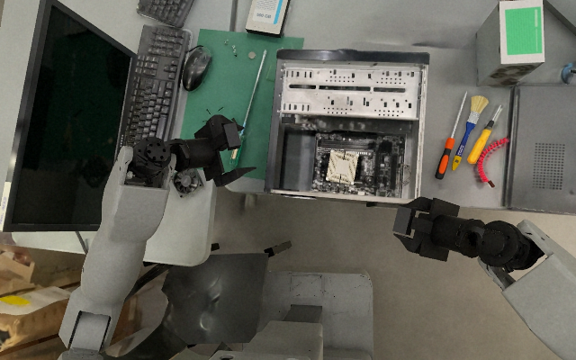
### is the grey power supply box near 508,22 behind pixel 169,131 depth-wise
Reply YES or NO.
NO.

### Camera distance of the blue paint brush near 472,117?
0.974 metres.

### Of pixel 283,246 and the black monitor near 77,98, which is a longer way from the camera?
Pixel 283,246.

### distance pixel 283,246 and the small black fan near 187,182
0.616 metres.

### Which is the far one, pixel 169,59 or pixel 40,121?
Pixel 169,59.

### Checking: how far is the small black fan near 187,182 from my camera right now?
1.065 metres.

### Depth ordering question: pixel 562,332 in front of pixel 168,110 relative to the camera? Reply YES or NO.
YES.

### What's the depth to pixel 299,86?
1.034 metres.

